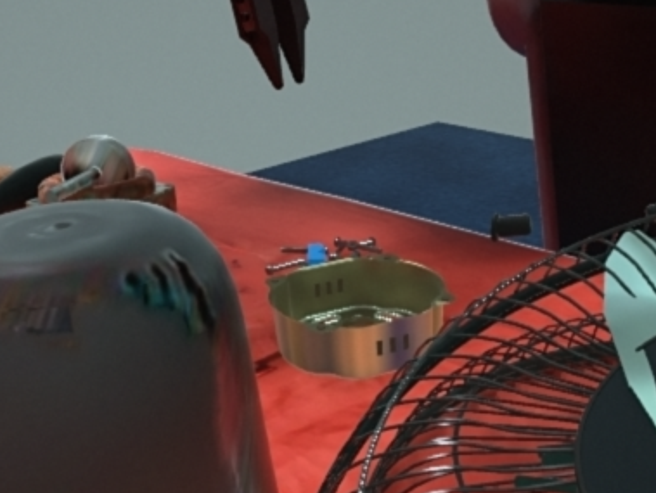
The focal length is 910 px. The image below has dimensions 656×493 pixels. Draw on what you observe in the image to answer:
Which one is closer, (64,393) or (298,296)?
(64,393)

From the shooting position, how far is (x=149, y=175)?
1.914ft

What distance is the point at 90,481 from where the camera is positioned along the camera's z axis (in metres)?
0.24

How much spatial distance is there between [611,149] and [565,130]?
1.81 inches

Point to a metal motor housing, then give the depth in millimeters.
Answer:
[341, 289], 462 millimeters

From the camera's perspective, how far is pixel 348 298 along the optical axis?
46.6 cm

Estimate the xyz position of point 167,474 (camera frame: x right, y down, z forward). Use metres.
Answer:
(-0.044, 0.063, 0.246)

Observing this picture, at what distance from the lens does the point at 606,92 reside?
0.72m

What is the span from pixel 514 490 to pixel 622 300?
0.07 m

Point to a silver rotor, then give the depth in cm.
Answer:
[106, 156], 56.9 cm

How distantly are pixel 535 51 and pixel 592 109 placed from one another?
73 millimetres

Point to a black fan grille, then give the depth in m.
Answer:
[632,454], 0.211 m

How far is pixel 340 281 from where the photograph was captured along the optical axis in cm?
46.0

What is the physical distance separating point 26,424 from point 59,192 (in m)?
0.28

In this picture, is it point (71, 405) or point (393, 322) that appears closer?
point (71, 405)

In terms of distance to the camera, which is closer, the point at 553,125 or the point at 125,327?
the point at 125,327

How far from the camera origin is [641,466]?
0.21 meters

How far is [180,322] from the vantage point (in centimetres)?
24.6

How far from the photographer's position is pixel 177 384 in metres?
0.24

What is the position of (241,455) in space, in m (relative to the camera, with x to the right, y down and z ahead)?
(-0.026, 0.063, 0.270)
